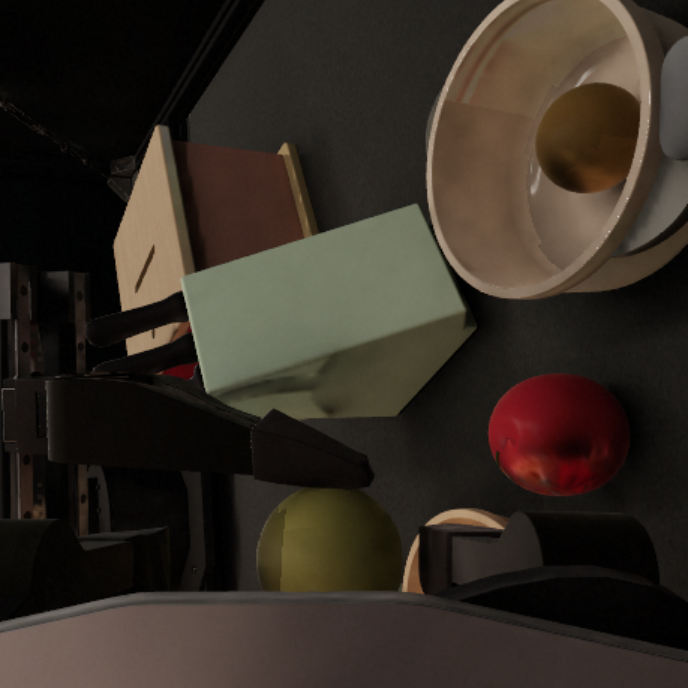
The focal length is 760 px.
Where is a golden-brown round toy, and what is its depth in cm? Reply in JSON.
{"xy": [586, 117], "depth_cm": 28.1}
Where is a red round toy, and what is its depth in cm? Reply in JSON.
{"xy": [574, 445], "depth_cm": 28.8}
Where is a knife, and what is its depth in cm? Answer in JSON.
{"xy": [158, 312], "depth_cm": 40.9}
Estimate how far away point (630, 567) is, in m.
0.117
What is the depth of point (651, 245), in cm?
25.1
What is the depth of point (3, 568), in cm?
11.6
